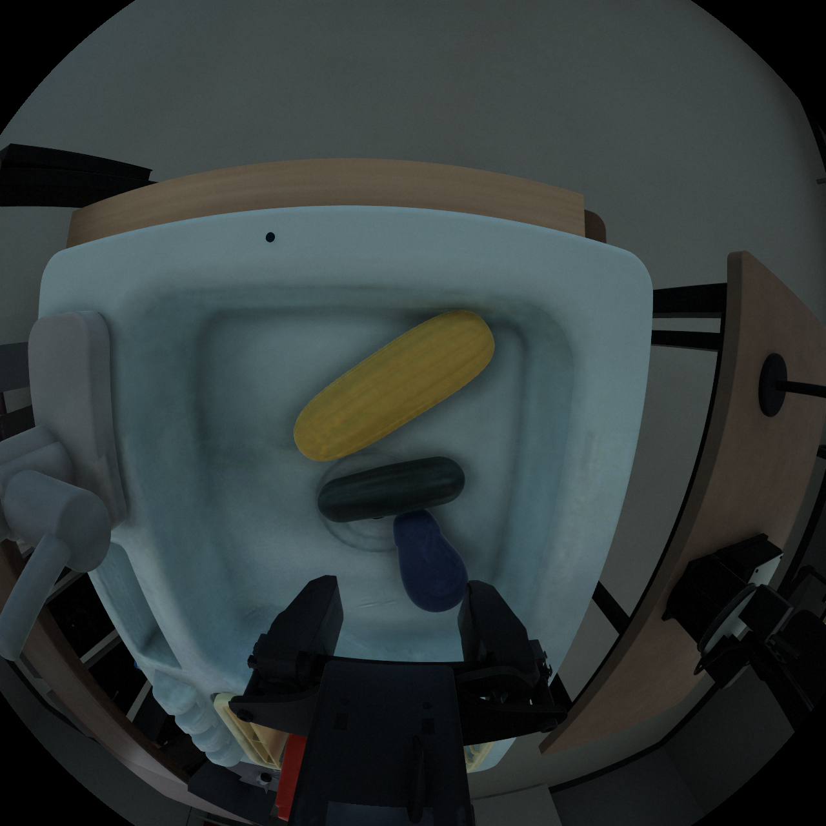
Operator: how wide the dark green cucumber is?
Robot: 2.4 cm
Operator: I'd like the real length of the dark green cucumber, please.
Robot: 6.9 cm
